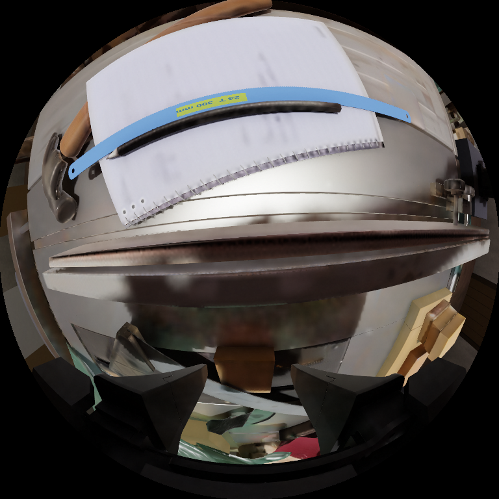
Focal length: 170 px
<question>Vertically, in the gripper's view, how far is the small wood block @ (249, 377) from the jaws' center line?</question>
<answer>2.2cm down.</answer>
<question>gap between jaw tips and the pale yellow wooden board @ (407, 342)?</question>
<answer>19.3cm.</answer>
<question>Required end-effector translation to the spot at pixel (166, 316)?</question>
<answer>6.9cm to the left, then 3.3cm up, then 1.9cm forward.</answer>
